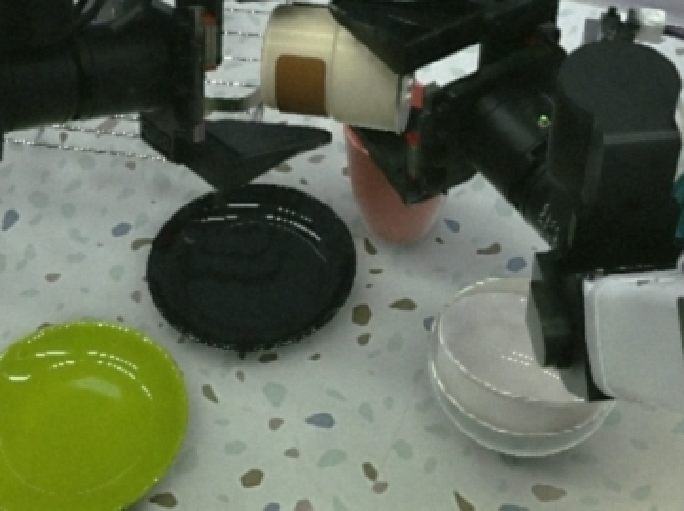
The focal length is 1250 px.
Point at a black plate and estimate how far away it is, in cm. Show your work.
Pixel: (249, 250)
Edge pixels: (148, 287), (356, 248)
Apparent span = √((356 - 148)² + (287 - 248)²) = 212 px
Real span ≈ 15.2 cm
Distance from the camera = focal length · real span / apparent span = 1250 · 15.2 / 212 = 89.6 cm
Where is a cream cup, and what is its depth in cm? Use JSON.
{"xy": [294, 70], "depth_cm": 72.3}
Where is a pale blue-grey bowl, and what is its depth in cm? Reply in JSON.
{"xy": [506, 443], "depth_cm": 74.5}
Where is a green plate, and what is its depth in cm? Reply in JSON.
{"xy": [35, 453], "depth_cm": 81.8}
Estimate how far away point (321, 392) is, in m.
0.841
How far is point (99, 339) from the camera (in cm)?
86.8
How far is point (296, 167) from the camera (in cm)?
98.2
